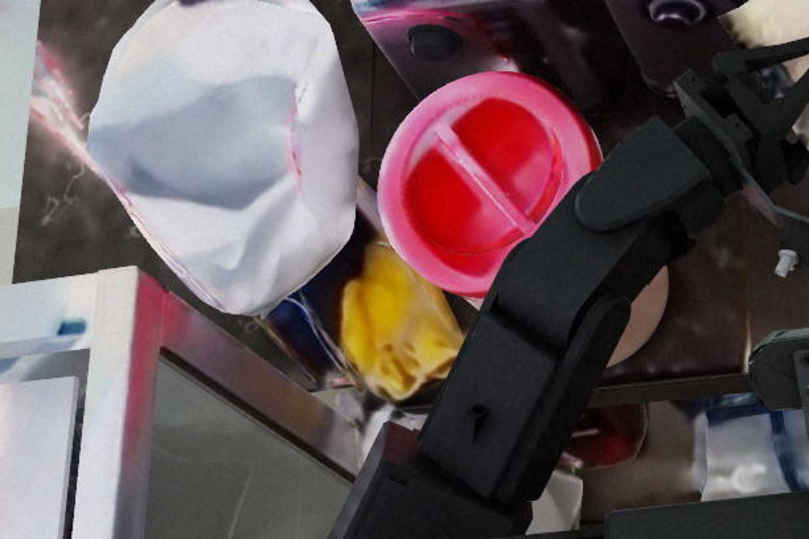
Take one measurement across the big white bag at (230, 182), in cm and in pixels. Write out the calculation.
Real size: about 19.5 cm
Opposite edges: (109, 185), (357, 180)
Size in pixels = sqrt((357 - 109)^2 + (185 - 180)^2) = 248 px
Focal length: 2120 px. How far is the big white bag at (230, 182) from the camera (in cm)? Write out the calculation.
Depth = focal length * real size / size in pixels = 2120 * 19.5 / 248 = 166.7 cm
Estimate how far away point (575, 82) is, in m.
1.736
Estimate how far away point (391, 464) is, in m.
1.316
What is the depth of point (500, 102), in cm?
155.7
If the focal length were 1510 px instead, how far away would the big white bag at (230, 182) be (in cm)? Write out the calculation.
Depth = focal length * real size / size in pixels = 1510 * 19.5 / 248 = 118.7 cm
